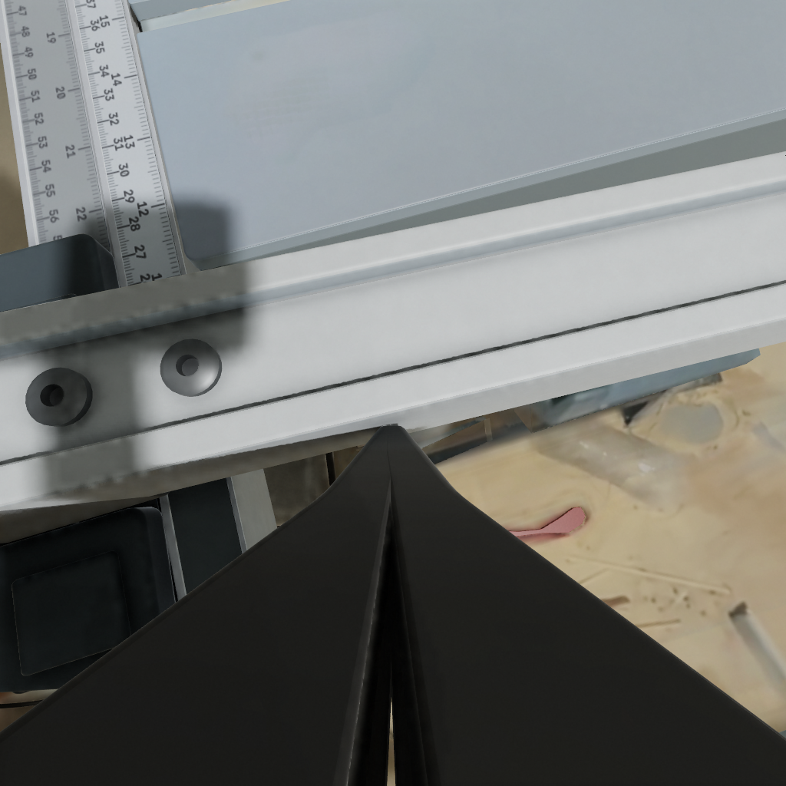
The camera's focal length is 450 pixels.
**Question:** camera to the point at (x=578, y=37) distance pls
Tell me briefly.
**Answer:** It's 15.2 cm away.

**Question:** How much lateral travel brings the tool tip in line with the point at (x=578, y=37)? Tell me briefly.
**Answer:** Just about 6.4 cm right.

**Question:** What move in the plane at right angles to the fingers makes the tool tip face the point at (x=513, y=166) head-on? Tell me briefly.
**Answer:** Translate 3.8 cm right and 4.4 cm up.

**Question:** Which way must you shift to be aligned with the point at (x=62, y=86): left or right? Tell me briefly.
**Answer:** left

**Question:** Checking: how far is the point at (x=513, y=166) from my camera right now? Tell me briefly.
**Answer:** Its depth is about 14.1 cm.

